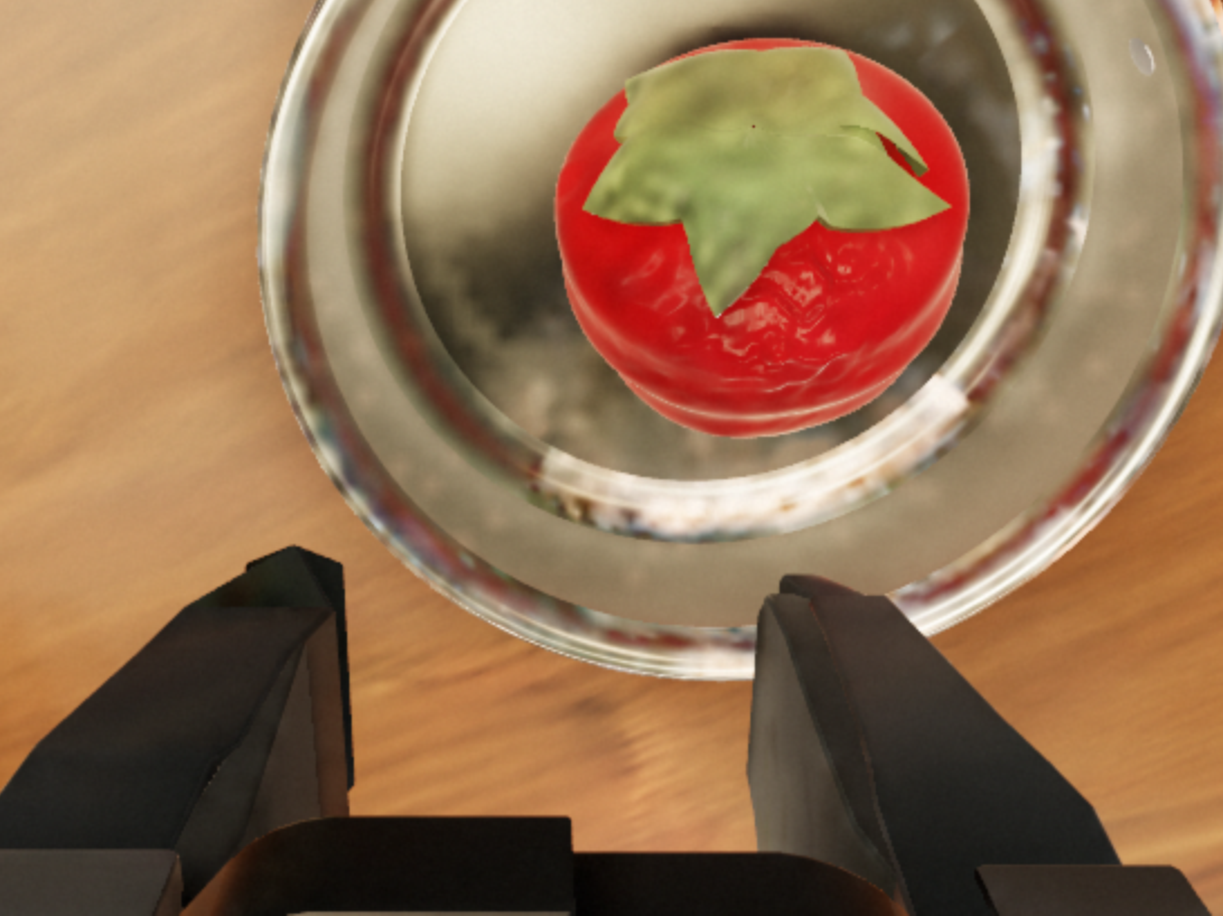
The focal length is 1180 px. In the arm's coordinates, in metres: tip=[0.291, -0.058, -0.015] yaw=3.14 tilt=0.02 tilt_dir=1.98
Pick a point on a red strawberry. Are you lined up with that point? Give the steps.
Red strawberry: at (699, 180)
Where the gripper would land: (540, 410)
Offset right in the image ≈ 0.014 m
Offset up in the image ≈ 0.038 m
Image right, in the arm's axes = (cos(yaw), sin(yaw)) = (cos(3.14), sin(3.14)) = (-1.000, 0.002)
Image up, in the arm's axes = (-sin(yaw), cos(yaw)) = (-0.002, -1.000)
Move = offset right · image right + offset up · image up = 0.014 · (-1.000, 0.002) + 0.038 · (-0.002, -1.000) = (-0.014, -0.038) m
New position = tip + move = (0.291, -0.058) + (-0.014, -0.038) = (0.277, -0.096) m
Distance to move = √((-0.014)² + (-0.038)²) = 0.040 m
Lined up (within 0.02 m)? 0.040 ≥ 0.02, so no
